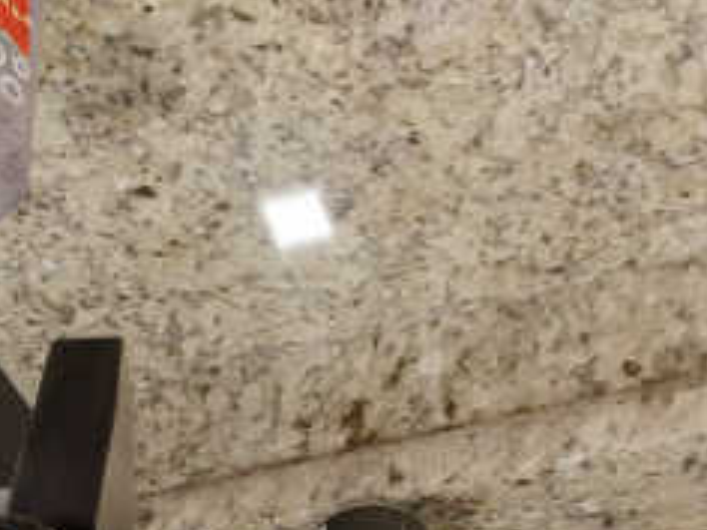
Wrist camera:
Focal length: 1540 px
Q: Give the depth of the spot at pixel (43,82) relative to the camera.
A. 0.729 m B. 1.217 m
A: A.
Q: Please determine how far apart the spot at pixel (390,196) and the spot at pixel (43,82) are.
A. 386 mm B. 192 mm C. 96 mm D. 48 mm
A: B.
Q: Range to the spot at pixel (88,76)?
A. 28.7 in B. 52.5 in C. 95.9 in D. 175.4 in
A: A.
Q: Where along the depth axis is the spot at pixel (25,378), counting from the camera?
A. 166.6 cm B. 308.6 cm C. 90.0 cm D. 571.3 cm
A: C.
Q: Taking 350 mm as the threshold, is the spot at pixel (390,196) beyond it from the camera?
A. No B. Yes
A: B.
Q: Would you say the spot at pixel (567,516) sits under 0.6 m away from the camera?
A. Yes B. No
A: B.
